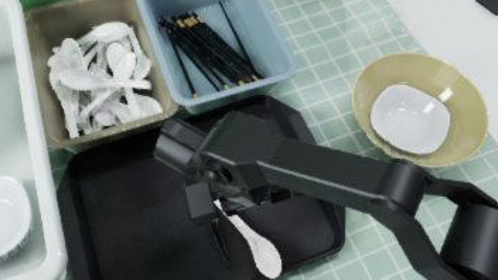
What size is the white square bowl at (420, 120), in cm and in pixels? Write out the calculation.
True span ≈ 12.7 cm
Edge pixels: (375, 102), (445, 138)
Span in pixels = sqrt((445 - 375)^2 + (138 - 102)^2) = 79 px
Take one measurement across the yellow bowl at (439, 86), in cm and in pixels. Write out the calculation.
True span ≈ 22.2 cm
Edge pixels: (352, 88), (487, 130)
Span in pixels = sqrt((487 - 352)^2 + (130 - 88)^2) = 141 px
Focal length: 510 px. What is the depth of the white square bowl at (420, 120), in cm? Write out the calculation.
Distance = focal length * true span / span in pixels = 510 * 12.7 / 79 = 82.0 cm
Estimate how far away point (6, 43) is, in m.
0.96
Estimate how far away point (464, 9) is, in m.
1.08
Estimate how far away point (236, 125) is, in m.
0.55
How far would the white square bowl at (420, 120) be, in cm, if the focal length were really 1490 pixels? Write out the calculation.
Distance = focal length * true span / span in pixels = 1490 * 12.7 / 79 = 239.5 cm
